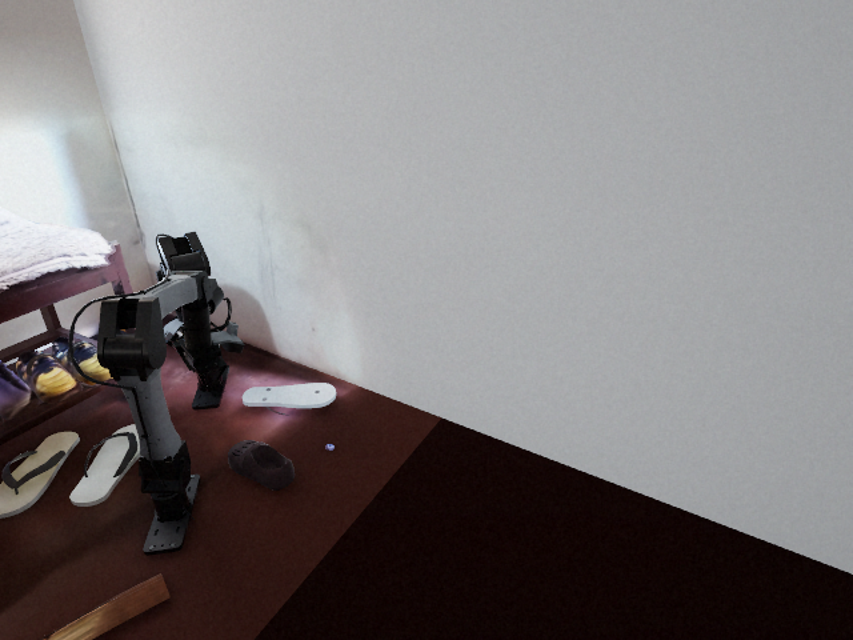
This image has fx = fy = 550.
Judging by the image, how wide do you think the dark clog is?
[A] 0.15m
[B] 0.08m
Answer: [B] 0.08m
I'm trying to figure out if the dark clog or the white flip flop seen at (315, 398) is closer to the camera. Which?
[A] the dark clog
[B] the white flip flop
Answer: [A] the dark clog
How much is the distance from the fluffy white cloth seen at (27, 244) to the white flip flop seen at (315, 398)?
[A] 0.73m
[B] 1.45m
Answer: [A] 0.73m
What is the depth value of the fluffy white cloth?
[A] 0.42m
[B] 1.20m
[C] 0.84m
[D] 0.59m
Answer: [B] 1.20m
